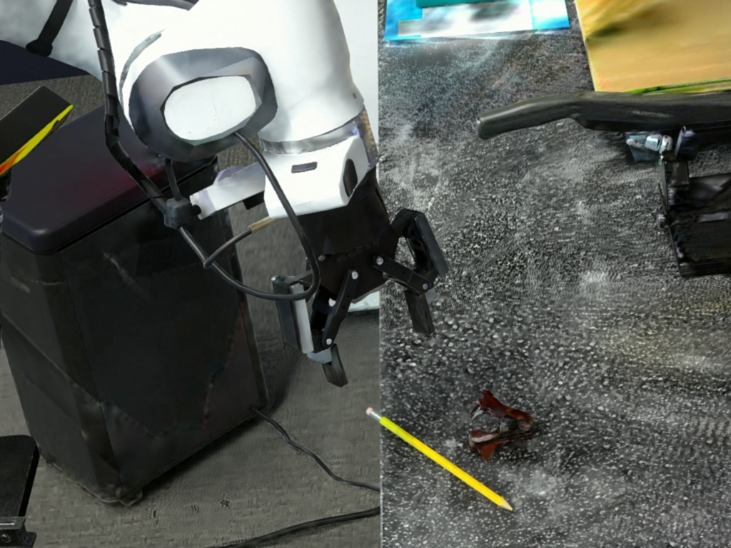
**Question:** hey which is further back, point (43,384) or the dark red staple remover seen at (514,422)
**Answer:** point (43,384)

**Question:** Tell me: the pencil seen at (382,420) or point (136,506), which is nearer the camera?
**Answer:** the pencil seen at (382,420)

**Question:** Distance of point (178,91) from the lens?
**Answer:** roughly 1.54 m

**Question:** How much greater is the camera distance to point (170,245) than to point (313,145)?
**Answer:** roughly 1.35 m

